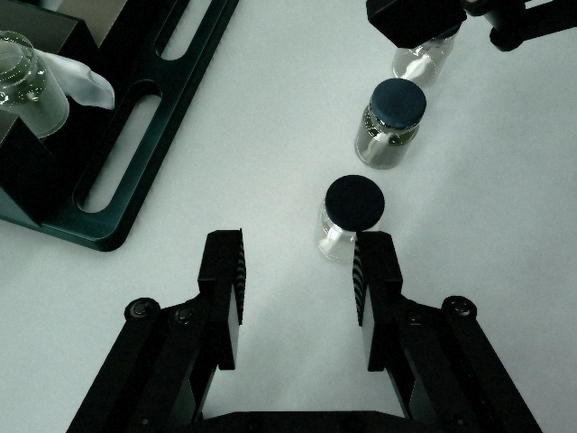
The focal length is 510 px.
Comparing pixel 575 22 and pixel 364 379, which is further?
pixel 364 379

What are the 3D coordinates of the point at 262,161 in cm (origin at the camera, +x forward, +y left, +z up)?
(20.2, 1.0, 2.2)

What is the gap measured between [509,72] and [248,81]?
11.6cm

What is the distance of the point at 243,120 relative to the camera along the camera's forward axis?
0.209 m

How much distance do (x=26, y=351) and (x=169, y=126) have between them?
0.311 feet

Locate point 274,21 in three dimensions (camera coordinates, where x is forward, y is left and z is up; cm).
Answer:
(23.0, 0.6, 8.9)

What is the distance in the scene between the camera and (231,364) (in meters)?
0.116

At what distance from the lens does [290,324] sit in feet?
0.581

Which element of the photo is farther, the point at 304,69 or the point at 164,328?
the point at 304,69

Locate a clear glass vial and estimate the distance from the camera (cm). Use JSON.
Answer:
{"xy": [375, 152], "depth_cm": 19.1}

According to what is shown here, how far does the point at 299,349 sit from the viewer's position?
0.570 feet

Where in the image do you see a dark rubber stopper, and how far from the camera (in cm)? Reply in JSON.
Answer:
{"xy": [357, 196], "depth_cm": 16.1}

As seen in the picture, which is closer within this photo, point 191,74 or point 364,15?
point 191,74

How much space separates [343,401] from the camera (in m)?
0.168

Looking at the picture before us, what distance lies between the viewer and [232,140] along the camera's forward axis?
0.205 m

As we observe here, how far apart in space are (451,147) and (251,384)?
0.401 feet

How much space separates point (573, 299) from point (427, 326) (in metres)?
0.110

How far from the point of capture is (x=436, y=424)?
91mm

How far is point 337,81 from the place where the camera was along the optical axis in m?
0.218
